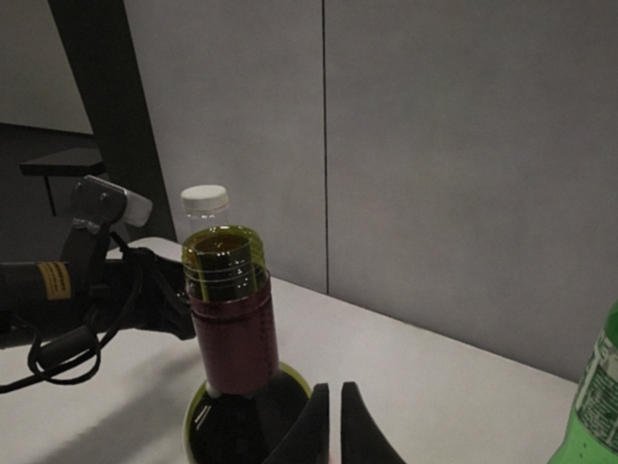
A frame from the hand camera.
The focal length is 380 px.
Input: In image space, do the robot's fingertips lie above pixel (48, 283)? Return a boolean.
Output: False.
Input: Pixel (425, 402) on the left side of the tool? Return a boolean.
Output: false
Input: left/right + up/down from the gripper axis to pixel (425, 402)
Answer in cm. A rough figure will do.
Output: Shift 8 cm right and 15 cm down.
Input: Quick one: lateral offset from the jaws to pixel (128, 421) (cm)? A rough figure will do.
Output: Close to 19 cm left.
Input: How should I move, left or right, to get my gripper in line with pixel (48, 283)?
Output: The answer is left.
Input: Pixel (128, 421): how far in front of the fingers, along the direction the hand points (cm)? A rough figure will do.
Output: Roughly 20 cm ahead of the tips.
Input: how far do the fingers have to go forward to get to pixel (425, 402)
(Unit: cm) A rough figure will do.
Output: Estimated 22 cm.
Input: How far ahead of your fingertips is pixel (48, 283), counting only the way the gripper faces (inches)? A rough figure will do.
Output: 6 in in the pointing direction.
